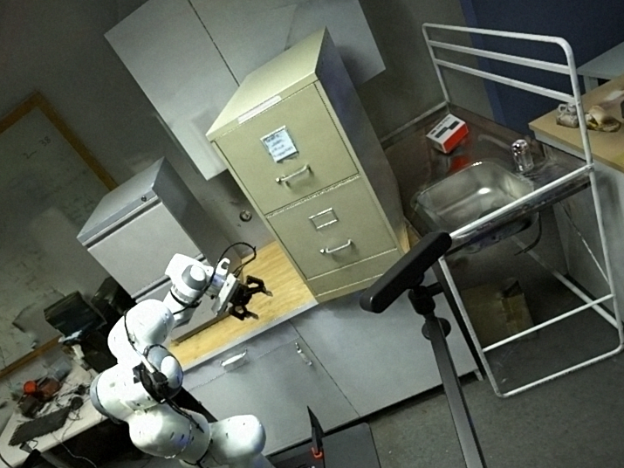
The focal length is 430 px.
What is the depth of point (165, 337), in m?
1.029
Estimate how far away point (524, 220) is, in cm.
154.3
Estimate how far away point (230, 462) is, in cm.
108.0
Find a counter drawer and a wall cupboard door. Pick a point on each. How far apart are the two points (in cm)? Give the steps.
Counter drawer: at (192, 376), depth ≈ 195.7 cm
Wall cupboard door: at (154, 53), depth ≈ 185.0 cm
Offset in the image plane ≈ 143.2 cm
Depth offset = 195.7 - 185.0 = 10.7 cm
Total distance = √(offset in the image plane² + depth offset²) = √(143.2² + 10.7²) = 143.6 cm
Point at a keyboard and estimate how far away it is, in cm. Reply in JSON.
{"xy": [33, 427], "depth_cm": 259.0}
